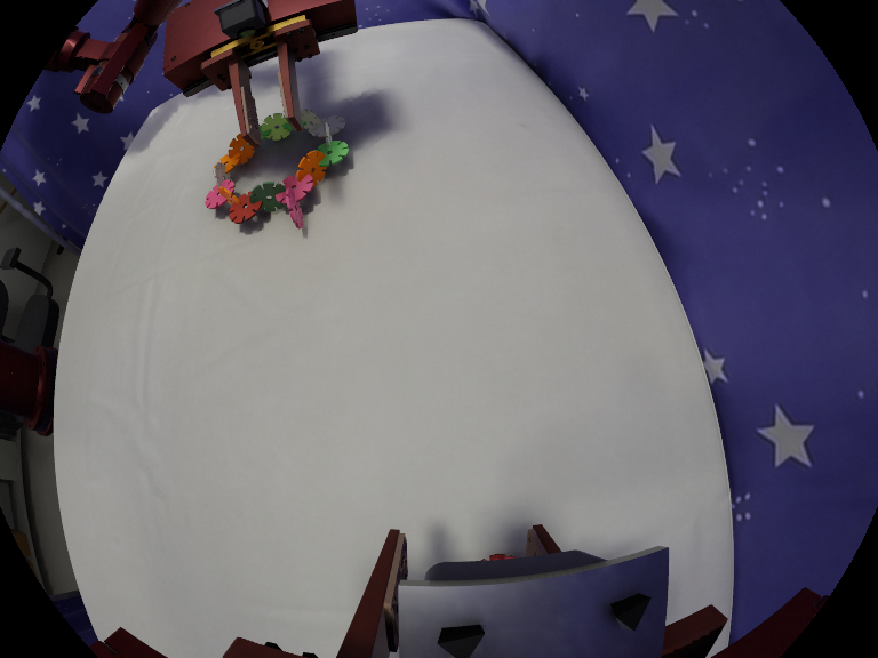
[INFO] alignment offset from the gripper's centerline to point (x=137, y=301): Left: 29 centimetres, then up: 12 centimetres
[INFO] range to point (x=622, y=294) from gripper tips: 19 centimetres
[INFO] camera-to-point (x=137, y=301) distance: 21 centimetres
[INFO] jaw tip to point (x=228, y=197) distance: 30 centimetres
